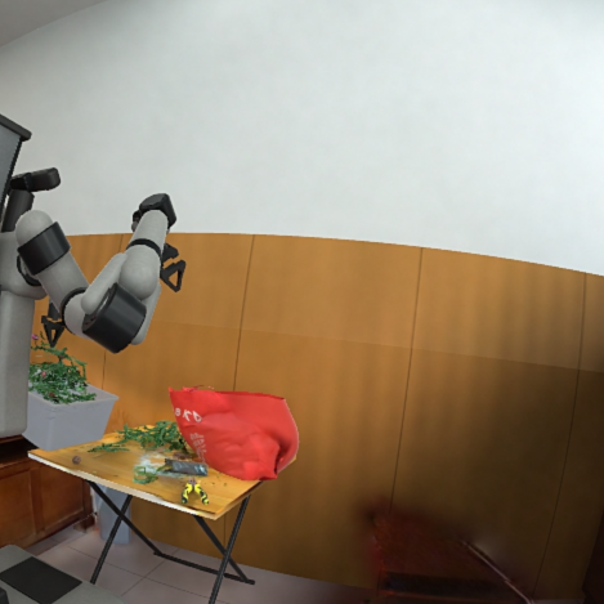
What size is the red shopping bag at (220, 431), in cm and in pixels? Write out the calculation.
True span ≈ 34.7 cm
Edges: (177, 426), (298, 442)
Span in the image = √((298 - 177)² + (442 - 426)²) = 122 px
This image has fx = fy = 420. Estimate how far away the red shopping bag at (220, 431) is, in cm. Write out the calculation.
Distance = focal length · true span / span in the image = 420 · 34.7 / 122 = 119.5 cm
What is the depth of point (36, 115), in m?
1.597
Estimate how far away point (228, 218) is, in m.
1.461
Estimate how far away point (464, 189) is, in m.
1.370
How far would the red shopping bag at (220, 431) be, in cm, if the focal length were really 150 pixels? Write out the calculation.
Distance = focal length · true span / span in the image = 150 · 34.7 / 122 = 42.7 cm
